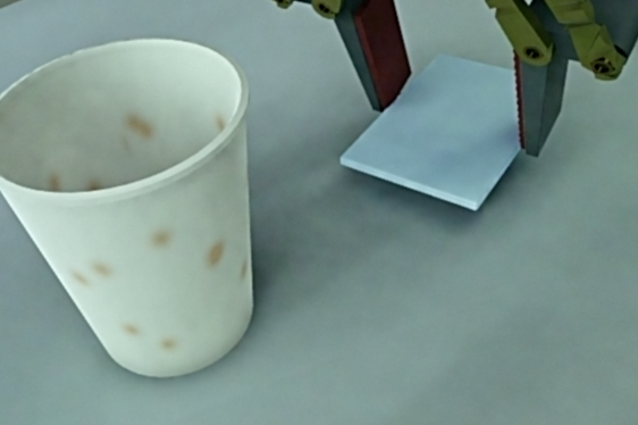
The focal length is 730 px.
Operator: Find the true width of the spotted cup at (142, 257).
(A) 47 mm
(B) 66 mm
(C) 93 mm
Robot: (B) 66 mm
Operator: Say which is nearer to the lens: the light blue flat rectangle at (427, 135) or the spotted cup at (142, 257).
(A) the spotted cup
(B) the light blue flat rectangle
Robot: (A) the spotted cup
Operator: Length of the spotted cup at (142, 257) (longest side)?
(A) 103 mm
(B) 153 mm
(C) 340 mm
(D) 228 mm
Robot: (A) 103 mm
